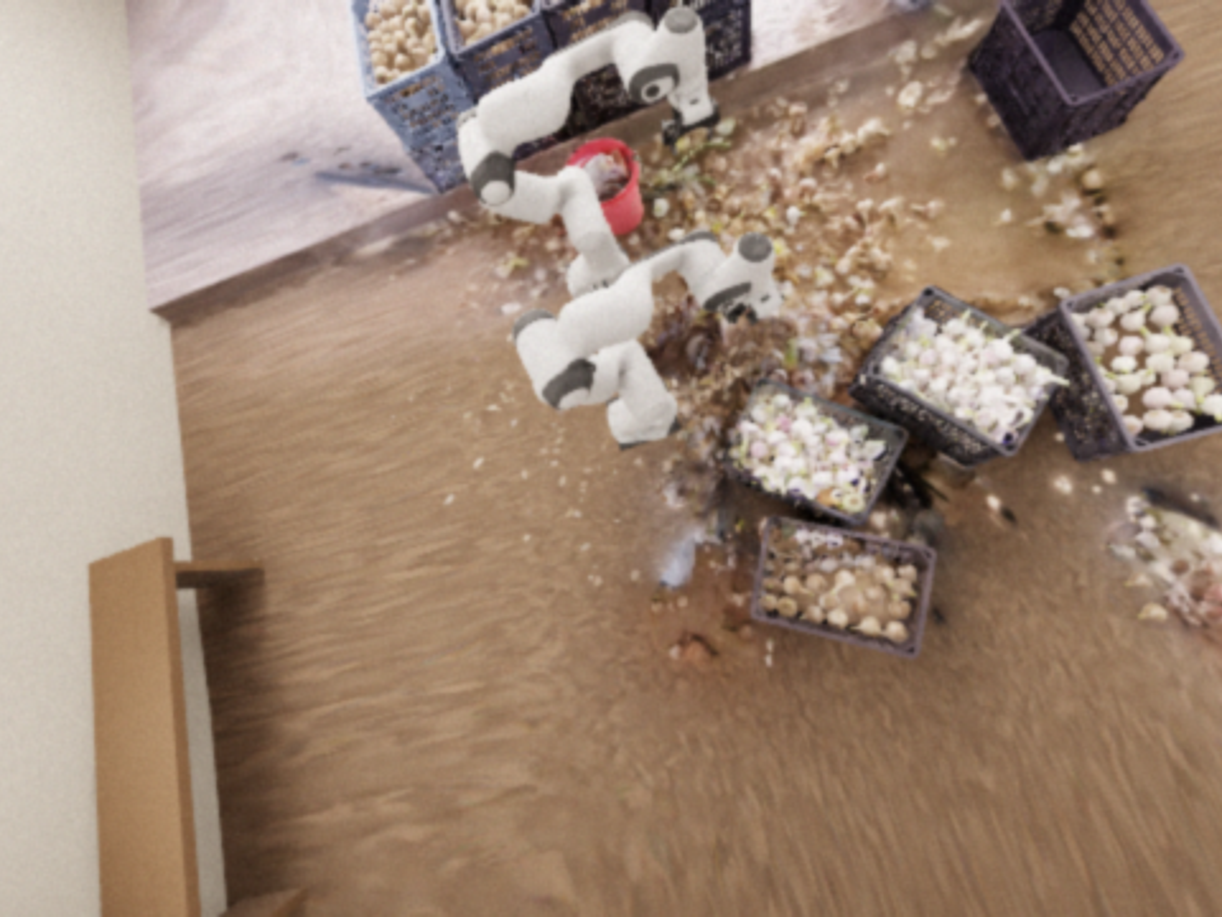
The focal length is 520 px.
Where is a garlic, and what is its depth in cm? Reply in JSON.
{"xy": [1144, 378], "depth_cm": 135.4}
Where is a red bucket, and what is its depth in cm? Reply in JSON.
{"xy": [619, 217], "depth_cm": 184.9}
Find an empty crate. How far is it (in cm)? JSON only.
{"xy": [1070, 90], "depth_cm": 166.0}
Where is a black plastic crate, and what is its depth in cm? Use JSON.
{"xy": [856, 390], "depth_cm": 156.7}
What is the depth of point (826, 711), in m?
1.56
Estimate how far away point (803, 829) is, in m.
1.52
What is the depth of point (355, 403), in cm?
213.9
